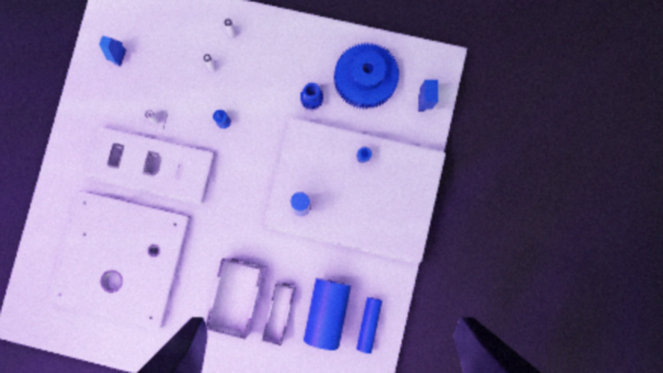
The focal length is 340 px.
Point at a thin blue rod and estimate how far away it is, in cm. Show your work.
Position in the image: (369, 326)
Edges: (363, 353), (374, 297)
Apparent size = √((374 − 363)² + (353 − 297)²) = 57 px
Physical size ≈ 5.1 cm
Depth = focal length × physical size / apparent size = 340 × 5.1 / 57 = 30.4 cm
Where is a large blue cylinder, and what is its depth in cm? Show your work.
Position in the image: (331, 317)
Edges: (320, 348), (333, 281)
Apparent size = √((333 − 320)² + (348 − 281)²) = 68 px
Physical size ≈ 5.9 cm
Depth = focal length × physical size / apparent size = 340 × 5.9 / 68 = 29.5 cm
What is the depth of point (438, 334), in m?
0.328
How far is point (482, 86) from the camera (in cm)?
34.0
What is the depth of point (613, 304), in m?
0.326
